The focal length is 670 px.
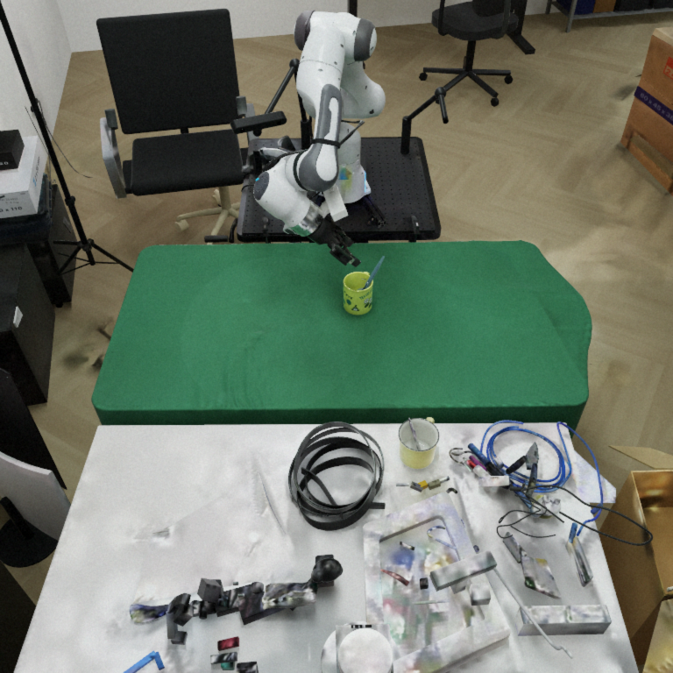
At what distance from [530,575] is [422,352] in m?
0.658

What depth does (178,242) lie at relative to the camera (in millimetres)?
3433

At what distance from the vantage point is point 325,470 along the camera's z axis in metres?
1.614

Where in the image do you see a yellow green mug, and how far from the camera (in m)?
[364, 301], 1.926 m

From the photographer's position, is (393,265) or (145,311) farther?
(393,265)

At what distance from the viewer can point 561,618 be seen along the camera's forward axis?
1.301 meters

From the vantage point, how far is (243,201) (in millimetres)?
2387

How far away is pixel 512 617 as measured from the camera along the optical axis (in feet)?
4.467

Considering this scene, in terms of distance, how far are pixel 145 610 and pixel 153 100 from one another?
2.477m

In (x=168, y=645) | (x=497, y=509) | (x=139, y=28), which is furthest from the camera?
(x=139, y=28)

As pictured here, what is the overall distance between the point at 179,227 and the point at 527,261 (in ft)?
6.473

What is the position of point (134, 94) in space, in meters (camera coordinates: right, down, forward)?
(-0.937, -1.124, 3.110)

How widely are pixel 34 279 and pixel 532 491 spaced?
2195 mm

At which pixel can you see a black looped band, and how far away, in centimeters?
(333, 527), 148.7 centimeters

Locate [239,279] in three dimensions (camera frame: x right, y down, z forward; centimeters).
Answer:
(-30.1, -17.8, 208.2)

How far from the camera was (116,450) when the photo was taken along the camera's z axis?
1660 mm

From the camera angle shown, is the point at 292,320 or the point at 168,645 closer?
the point at 168,645

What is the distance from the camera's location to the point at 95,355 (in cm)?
287.6

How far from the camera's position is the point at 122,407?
1.726 meters
